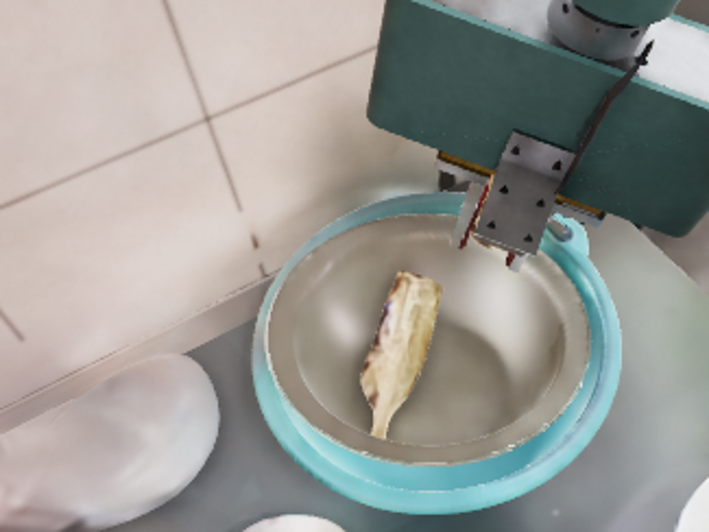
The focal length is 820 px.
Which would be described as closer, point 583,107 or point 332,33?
point 583,107

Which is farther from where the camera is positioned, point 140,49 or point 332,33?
point 332,33

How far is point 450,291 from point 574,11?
11.76 inches

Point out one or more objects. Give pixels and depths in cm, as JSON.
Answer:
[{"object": "food", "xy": [393, 356], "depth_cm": 52.1}]

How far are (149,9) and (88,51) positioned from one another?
0.037 m

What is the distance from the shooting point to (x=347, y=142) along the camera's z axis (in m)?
0.560

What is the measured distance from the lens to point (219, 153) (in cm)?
51.4

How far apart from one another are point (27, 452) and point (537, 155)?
37.7 centimetres

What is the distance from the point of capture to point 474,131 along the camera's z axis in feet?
1.111

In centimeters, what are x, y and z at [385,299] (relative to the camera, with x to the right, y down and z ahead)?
(2.1, 2.3, 56.2)

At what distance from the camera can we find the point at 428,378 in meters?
0.531

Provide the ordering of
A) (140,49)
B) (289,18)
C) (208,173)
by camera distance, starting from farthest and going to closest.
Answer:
(208,173), (289,18), (140,49)

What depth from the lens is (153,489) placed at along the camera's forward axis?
0.539m

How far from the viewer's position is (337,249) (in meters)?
0.540

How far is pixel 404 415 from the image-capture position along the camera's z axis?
51.3 cm

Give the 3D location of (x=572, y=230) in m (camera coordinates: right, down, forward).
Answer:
(0.142, -0.023, 0.526)

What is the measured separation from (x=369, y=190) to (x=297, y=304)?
0.130 m

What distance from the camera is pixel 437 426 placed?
0.508 metres
